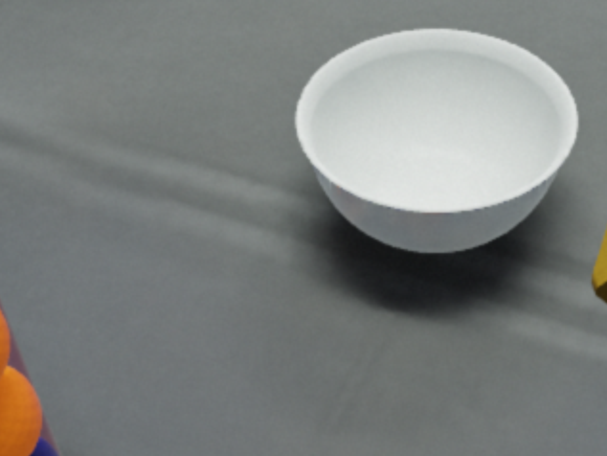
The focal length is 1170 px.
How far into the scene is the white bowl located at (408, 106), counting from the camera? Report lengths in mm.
The camera is 524 millimeters from the white bowl located at (408, 106).
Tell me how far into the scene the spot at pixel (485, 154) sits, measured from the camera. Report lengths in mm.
The camera is 516 millimeters from the spot at pixel (485, 154).
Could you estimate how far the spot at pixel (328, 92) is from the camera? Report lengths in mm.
The depth is 499 millimeters.
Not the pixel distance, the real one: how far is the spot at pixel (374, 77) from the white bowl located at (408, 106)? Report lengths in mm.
approx 22 millimeters
